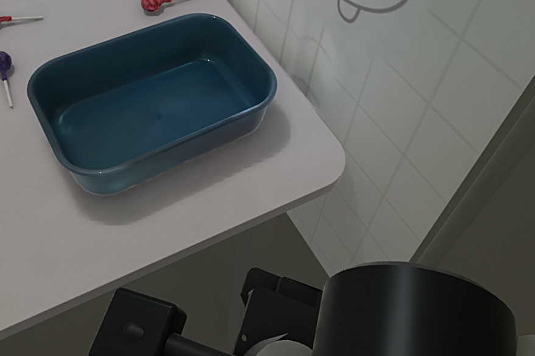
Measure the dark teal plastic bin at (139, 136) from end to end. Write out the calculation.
Real size: about 24.5 cm
Edges: (49, 142), (254, 49)
Size in the image = sqrt((254 - 49)^2 + (142 - 49)^2) = 225 px
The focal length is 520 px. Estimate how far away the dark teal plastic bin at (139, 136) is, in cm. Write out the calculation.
Depth = focal length * real size / size in the image = 520 * 24.5 / 225 = 56.6 cm
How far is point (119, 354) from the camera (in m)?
0.281
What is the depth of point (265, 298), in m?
0.318
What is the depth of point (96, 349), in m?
0.286
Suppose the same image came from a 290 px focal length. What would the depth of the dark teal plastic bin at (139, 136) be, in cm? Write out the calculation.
Depth = focal length * real size / size in the image = 290 * 24.5 / 225 = 31.6 cm
